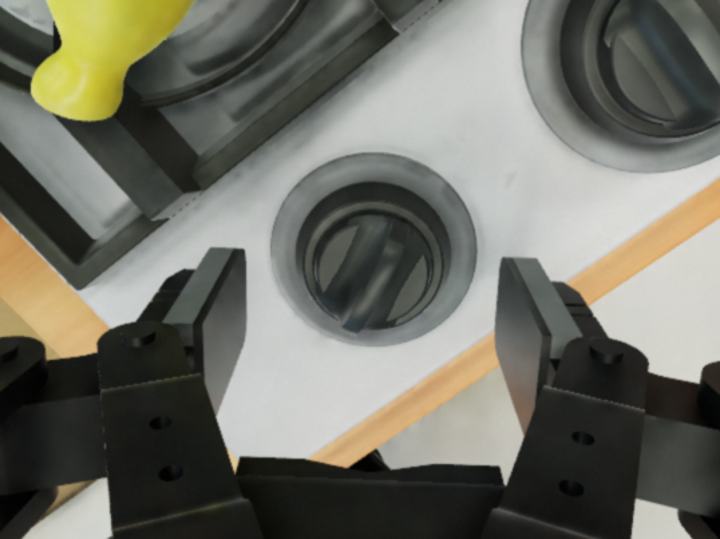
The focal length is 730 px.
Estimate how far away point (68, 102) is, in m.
0.132
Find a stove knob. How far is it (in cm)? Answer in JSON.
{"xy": [362, 254], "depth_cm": 16.0}
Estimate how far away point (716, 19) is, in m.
0.142
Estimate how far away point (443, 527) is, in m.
0.076
